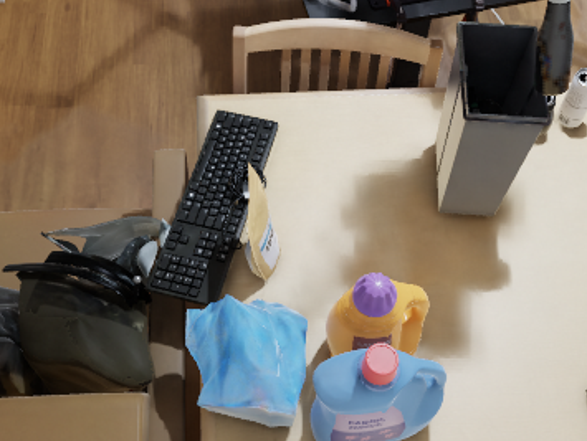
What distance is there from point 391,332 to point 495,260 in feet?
1.254

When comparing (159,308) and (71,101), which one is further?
(71,101)

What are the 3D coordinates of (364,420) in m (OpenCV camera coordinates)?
(0.112, 0.314, 1.391)

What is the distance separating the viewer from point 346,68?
1.993 meters

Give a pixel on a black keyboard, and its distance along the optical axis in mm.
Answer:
(197, 263), 1678 mm

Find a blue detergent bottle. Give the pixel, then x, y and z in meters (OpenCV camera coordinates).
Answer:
(346,387), at (0.081, 0.253, 1.340)

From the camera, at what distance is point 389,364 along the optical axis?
1.302 metres

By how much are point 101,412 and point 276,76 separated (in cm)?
168.4

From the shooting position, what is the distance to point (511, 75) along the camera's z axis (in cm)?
168.2

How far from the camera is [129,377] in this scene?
1.604 m

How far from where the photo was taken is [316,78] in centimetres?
293.9

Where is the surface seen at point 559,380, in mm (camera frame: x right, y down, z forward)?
(488, 293, 1617)

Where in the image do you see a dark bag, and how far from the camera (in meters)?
(58, 321), 1.641 meters

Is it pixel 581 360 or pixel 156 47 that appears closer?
pixel 581 360

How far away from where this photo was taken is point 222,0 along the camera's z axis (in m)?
3.103

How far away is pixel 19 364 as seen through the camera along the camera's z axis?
5.442 ft

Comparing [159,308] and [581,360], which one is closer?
[581,360]

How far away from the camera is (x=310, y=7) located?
2077 millimetres

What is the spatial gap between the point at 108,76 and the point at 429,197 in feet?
4.926

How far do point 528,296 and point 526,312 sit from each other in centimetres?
3.6
